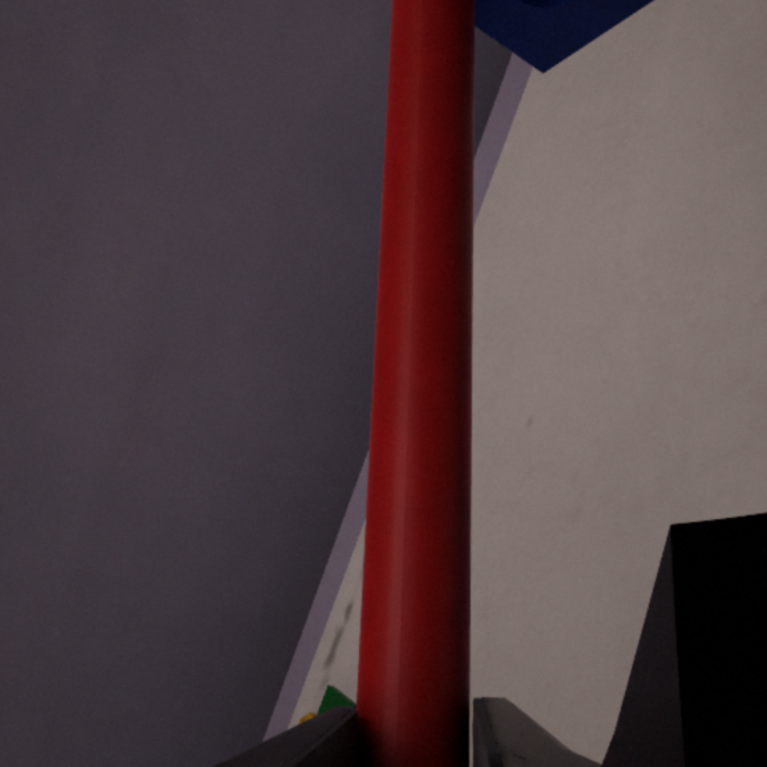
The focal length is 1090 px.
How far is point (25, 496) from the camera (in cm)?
42.8
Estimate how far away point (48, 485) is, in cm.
43.3
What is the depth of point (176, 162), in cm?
44.4
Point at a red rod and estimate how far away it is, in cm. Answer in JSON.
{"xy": [428, 685], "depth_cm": 11.1}
